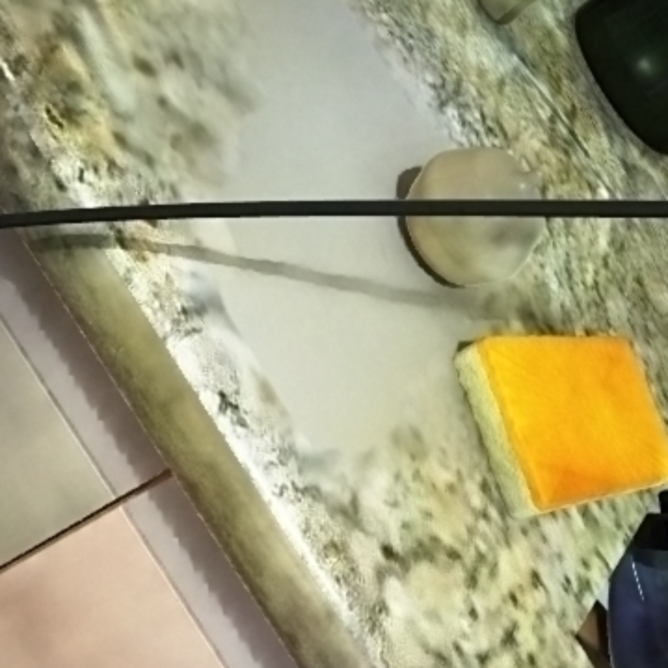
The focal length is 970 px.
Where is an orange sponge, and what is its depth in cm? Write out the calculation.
Pixel: (566, 417)
Endpoints: (538, 337), (596, 500)
Size in the image = sqrt((596 - 538)^2 + (500 - 337)^2) = 173 px
Real size: about 6.9 cm
Depth = focal length * real size / size in the image = 970 * 6.9 / 173 = 38.7 cm
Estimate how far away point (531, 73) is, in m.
0.553
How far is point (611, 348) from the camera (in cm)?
43.9
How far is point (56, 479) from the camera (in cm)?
40.0
